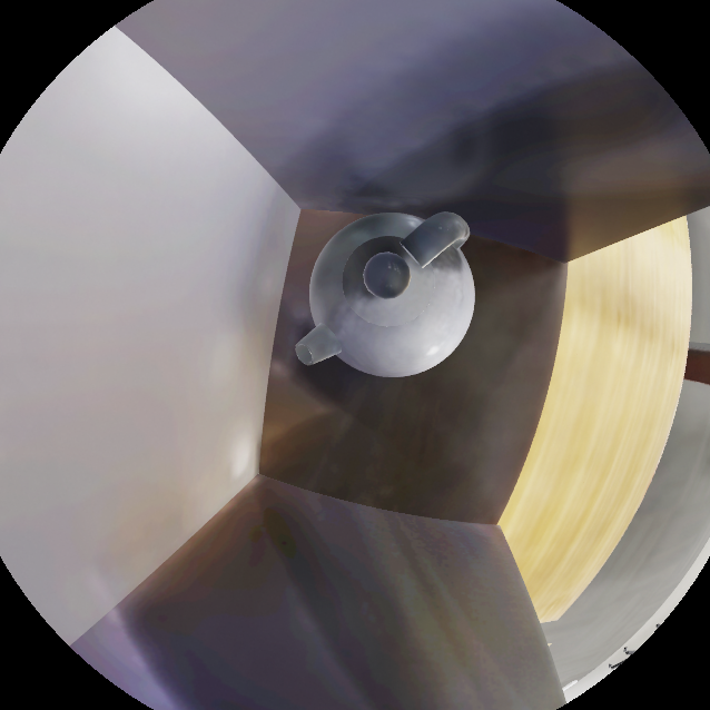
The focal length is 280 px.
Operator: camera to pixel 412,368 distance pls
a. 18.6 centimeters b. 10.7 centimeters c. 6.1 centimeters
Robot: a
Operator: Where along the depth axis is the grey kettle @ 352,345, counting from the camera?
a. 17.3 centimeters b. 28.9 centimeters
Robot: a
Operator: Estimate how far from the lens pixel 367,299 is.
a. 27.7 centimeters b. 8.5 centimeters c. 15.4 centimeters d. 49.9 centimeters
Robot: c
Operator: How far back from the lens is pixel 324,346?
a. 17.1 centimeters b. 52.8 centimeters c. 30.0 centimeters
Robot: a
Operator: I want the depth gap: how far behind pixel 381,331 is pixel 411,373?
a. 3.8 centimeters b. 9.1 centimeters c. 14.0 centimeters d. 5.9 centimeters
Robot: a
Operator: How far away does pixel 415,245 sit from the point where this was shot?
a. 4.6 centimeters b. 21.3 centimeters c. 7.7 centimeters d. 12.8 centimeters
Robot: d
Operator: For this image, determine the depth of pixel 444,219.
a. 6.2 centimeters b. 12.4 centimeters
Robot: b
